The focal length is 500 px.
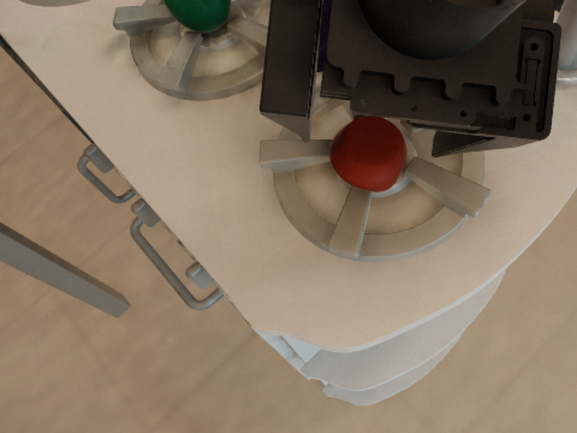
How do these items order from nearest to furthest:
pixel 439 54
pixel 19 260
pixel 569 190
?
pixel 439 54 → pixel 569 190 → pixel 19 260

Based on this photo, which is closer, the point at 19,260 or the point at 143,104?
the point at 143,104

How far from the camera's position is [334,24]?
191 millimetres

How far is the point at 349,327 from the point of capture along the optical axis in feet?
0.914

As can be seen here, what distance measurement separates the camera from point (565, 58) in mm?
308

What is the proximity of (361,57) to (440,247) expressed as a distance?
0.139 metres

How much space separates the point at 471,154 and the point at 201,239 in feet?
0.570

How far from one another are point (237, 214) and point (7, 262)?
0.404 meters

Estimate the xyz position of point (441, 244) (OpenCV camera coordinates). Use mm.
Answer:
(89, 16, 289)

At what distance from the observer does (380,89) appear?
19.7 cm

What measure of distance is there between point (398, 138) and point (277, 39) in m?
0.105

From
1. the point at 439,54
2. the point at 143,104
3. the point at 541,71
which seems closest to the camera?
the point at 439,54

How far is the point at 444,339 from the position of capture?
1.606 ft

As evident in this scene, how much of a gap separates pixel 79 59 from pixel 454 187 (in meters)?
0.302

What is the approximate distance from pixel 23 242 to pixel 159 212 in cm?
35.4

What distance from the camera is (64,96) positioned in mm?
383

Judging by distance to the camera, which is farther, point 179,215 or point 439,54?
point 179,215

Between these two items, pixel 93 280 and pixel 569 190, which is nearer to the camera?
pixel 569 190

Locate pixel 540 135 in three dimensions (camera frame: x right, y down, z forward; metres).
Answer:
(0.106, -0.034, 0.210)

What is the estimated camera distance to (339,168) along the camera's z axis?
0.919 feet

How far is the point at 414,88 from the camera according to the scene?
197 millimetres

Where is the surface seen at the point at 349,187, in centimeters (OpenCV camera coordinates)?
(3.7, -1.8, 30.7)

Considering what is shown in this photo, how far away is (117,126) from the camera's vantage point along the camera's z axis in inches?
14.30
